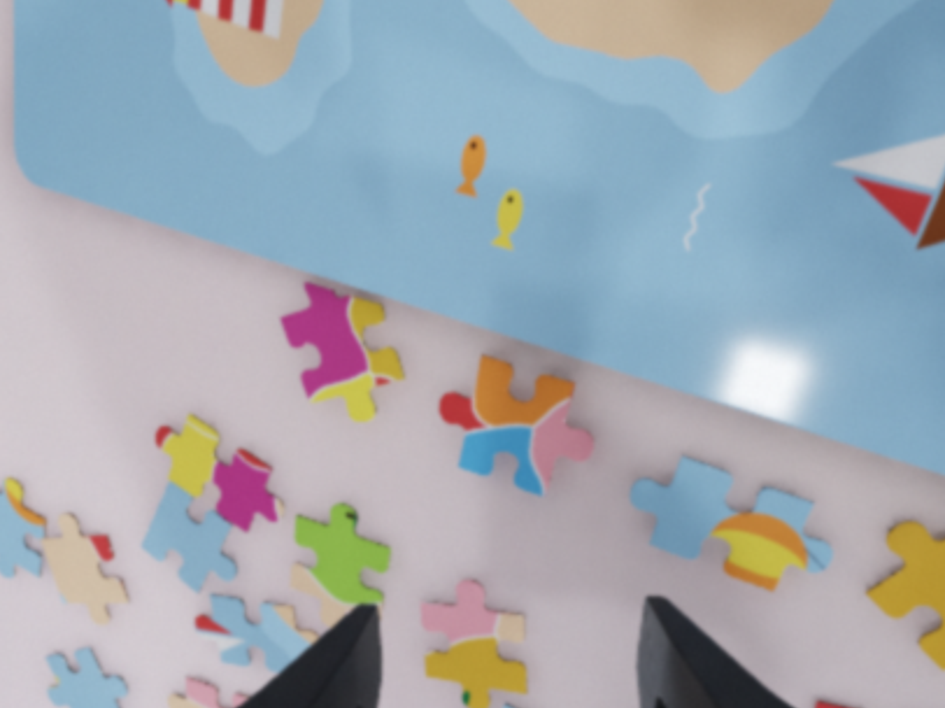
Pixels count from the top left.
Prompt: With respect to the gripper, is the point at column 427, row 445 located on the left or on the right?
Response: left

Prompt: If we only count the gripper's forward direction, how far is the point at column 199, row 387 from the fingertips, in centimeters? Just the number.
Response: 9

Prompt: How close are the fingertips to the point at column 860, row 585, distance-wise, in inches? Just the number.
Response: 3

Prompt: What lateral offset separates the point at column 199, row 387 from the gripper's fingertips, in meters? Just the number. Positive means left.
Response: +0.08

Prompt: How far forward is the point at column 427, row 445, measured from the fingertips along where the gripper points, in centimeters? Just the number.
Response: 7

